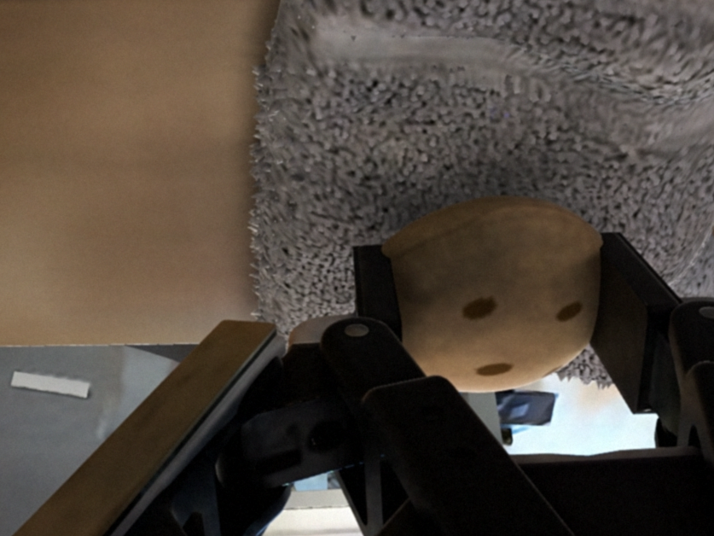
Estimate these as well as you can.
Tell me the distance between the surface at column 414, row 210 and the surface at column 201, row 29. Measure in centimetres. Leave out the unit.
6.4
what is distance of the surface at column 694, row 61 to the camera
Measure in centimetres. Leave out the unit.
15.7
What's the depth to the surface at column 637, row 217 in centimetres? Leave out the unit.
20.0
